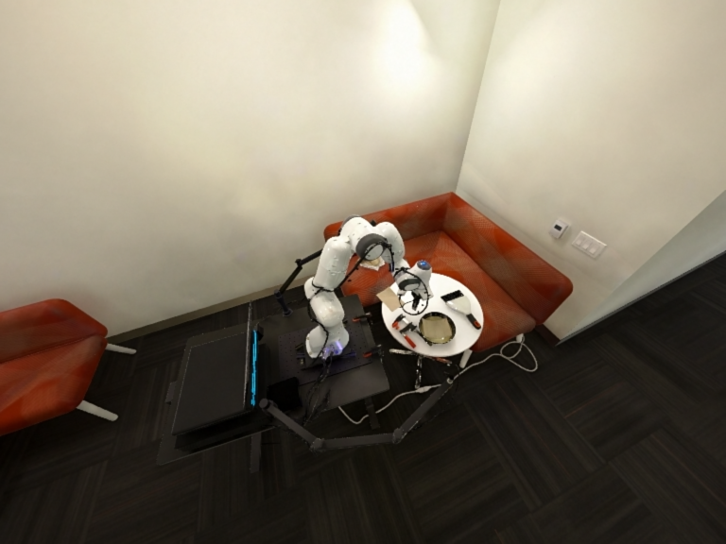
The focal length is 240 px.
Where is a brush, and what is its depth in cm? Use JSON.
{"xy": [454, 301], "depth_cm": 147.7}
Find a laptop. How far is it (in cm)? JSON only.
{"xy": [216, 388], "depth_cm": 100.8}
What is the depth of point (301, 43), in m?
1.391
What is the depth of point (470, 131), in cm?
216.2
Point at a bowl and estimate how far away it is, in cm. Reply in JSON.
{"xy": [452, 326], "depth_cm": 134.8}
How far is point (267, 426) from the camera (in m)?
1.046
